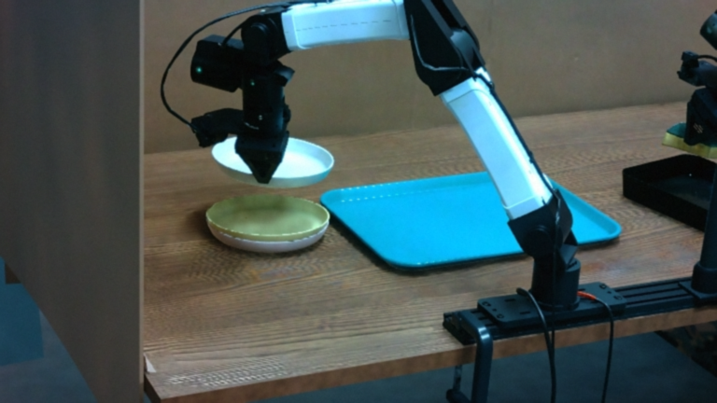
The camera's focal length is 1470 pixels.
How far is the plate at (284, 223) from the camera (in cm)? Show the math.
Real size ≈ 18.3 cm
Edge pixels: (207, 218), (328, 218)
Size in pixels = 328 - 207 = 121 px
Depth = focal length × real size / size in pixels = 1470 × 18.3 / 121 = 222.3 cm
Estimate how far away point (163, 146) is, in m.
2.560
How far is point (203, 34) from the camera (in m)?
2.502
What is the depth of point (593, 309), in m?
1.972
